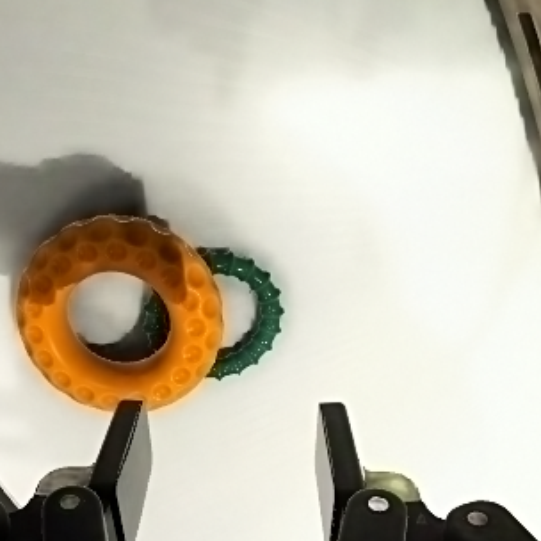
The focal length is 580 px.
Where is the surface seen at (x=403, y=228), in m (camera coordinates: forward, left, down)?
(0.268, -0.063, -0.020)

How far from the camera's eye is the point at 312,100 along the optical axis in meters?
0.235

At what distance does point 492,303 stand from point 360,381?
0.085m

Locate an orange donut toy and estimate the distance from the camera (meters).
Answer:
(105, 250), 0.210 meters

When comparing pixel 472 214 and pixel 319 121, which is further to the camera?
pixel 472 214

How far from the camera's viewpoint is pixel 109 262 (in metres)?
0.212

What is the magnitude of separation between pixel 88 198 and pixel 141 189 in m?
0.023

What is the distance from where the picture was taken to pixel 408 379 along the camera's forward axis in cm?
30.5

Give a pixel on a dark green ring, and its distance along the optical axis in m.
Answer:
(258, 285), 0.249 m

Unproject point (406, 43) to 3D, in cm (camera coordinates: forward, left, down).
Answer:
(23.4, -6.0, -9.9)

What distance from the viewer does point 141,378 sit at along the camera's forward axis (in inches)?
9.15

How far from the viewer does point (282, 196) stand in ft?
0.814

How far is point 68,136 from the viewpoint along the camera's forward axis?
8.52 inches

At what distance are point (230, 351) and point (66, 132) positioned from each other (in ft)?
0.413

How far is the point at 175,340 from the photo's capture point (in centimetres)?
22.7

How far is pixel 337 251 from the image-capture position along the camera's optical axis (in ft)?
0.869

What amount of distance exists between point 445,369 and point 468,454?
7.8cm

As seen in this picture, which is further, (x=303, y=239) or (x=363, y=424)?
(x=363, y=424)
